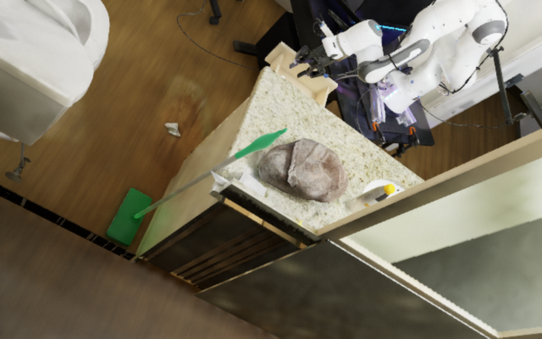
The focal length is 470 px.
| the spot at (475,291) camera distance | 1.44 metres |
| depth reading for the mop at (133,212) | 2.06 metres |
| foreground pick, the spot at (195,40) vs the spot at (528,103) | the spot at (528,103) |
